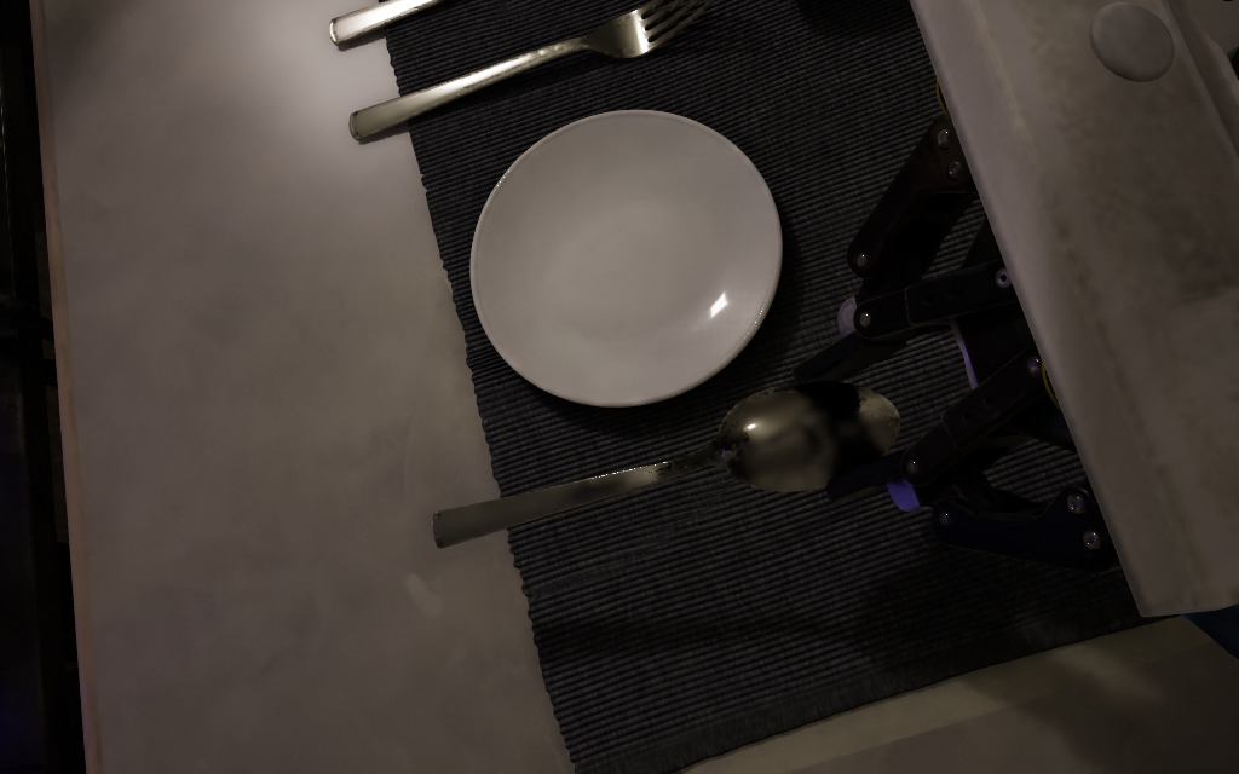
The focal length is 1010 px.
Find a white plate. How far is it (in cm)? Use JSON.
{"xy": [672, 278], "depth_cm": 44.8}
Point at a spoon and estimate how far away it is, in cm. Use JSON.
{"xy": [806, 426], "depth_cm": 34.6}
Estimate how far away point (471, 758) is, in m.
0.418
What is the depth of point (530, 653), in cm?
42.5
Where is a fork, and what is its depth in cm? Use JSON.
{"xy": [370, 16], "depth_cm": 51.6}
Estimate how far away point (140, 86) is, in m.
0.538
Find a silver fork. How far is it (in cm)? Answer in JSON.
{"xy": [626, 38], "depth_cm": 48.6}
